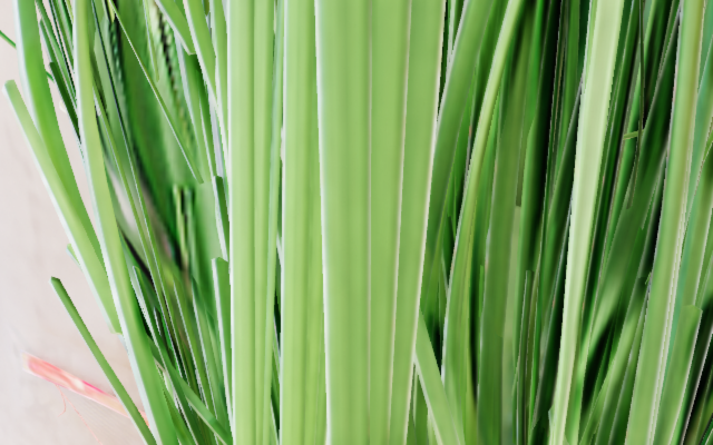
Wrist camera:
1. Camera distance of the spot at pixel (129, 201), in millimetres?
156 mm
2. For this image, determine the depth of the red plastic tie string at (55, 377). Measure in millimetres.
271 mm
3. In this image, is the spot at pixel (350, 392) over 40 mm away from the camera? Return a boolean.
true
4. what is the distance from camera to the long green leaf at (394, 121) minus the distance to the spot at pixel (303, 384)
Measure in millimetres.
-56 mm
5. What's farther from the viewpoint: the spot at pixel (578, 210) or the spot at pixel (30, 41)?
the spot at pixel (30, 41)
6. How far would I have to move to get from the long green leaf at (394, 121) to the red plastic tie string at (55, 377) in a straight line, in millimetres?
252 mm
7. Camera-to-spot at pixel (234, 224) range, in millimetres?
125 mm
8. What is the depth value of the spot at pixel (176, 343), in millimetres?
163 mm
